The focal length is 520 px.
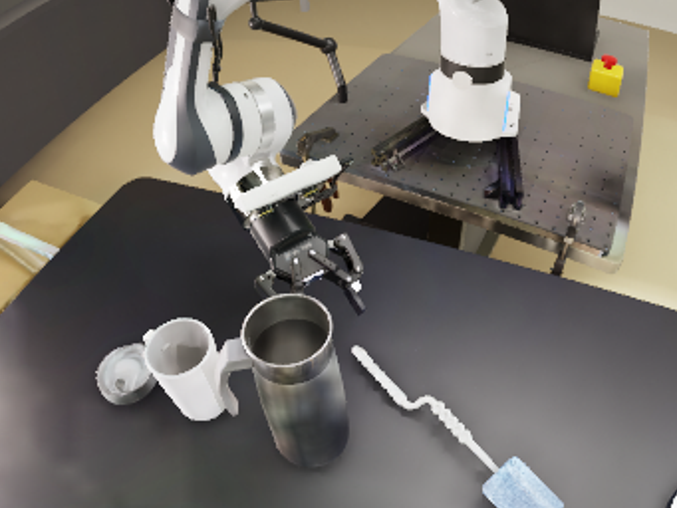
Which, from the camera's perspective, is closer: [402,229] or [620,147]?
[620,147]

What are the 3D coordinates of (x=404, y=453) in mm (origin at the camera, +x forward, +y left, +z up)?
(606, -83, -243)

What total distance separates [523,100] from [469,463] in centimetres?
81.9

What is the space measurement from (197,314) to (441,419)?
0.400m

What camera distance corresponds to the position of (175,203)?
977mm

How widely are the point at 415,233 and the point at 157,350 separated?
2.787 feet

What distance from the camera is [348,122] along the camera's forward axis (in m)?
1.055

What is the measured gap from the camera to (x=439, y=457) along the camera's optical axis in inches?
23.55

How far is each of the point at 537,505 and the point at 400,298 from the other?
36.9 centimetres

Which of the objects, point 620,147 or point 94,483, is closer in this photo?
point 94,483

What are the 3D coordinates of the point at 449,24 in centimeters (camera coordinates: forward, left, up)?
(76.8, -18.2, 36.3)

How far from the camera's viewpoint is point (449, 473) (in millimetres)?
583

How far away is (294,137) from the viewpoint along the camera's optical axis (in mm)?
1025

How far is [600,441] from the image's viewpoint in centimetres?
58.7

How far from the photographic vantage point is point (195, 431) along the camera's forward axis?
641 millimetres

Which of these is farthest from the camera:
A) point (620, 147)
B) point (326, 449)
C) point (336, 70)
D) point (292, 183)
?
point (336, 70)

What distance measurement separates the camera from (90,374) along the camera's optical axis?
27.95 inches
